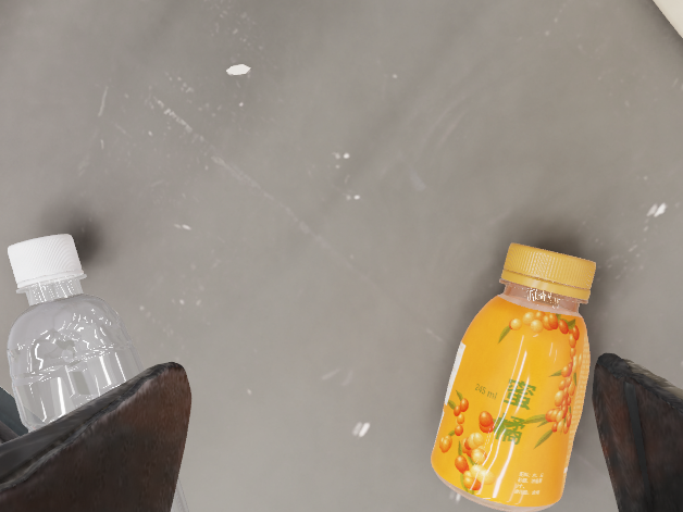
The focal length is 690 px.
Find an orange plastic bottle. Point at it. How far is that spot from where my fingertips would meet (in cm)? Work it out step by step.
Where the fingertips would meet: at (392, 351), depth ≈ 14.1 cm
Orange plastic bottle: at (486, 451), depth ≈ 29.9 cm
Forward = object depth - fingertip depth = 29.9 - 14.1 = 15.8 cm
Right of the fingertips ≈ 4.2 cm
Down from the fingertips ≈ 5.5 cm
Total distance = √(forward² + right² + down²) = √(15.8² + 4.2² + 5.5²) = 17.2 cm
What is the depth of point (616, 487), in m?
0.134
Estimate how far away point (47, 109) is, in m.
0.366
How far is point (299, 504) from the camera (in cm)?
38.3
